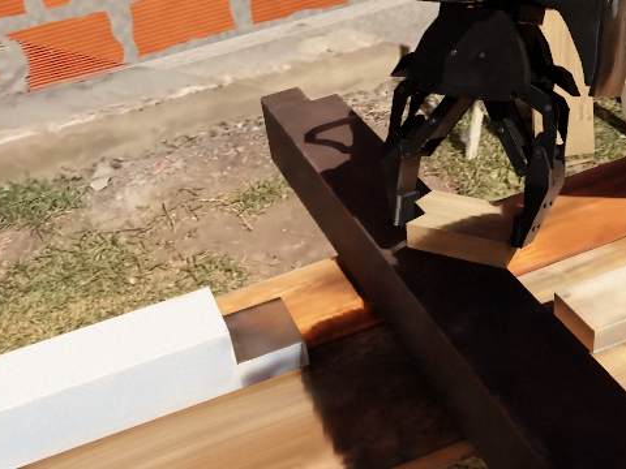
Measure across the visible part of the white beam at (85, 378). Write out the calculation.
Actual size ≈ 7.4 cm
Opposite edges: (70, 332), (105, 437)
Apparent size = √((105 - 70)² + (437 - 332)²) = 111 px
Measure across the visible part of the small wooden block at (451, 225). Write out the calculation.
Actual size ≈ 6.1 cm
Opposite edges: (414, 218), (511, 237)
Apparent size = √((511 - 414)² + (237 - 218)²) = 99 px
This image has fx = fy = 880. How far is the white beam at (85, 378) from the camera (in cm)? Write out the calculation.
Distance from the camera = focal length × actual size / apparent size = 880 × 7.4 / 111 = 58.7 cm
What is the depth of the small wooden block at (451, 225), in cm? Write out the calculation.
Distance from the camera = focal length × actual size / apparent size = 880 × 6.1 / 99 = 54.2 cm
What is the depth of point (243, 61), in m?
2.19
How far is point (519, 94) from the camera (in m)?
0.49
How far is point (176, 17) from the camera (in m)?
2.16
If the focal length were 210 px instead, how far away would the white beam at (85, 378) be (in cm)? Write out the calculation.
Distance from the camera = focal length × actual size / apparent size = 210 × 7.4 / 111 = 14.0 cm
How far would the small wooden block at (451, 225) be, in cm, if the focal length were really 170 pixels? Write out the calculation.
Distance from the camera = focal length × actual size / apparent size = 170 × 6.1 / 99 = 10.5 cm
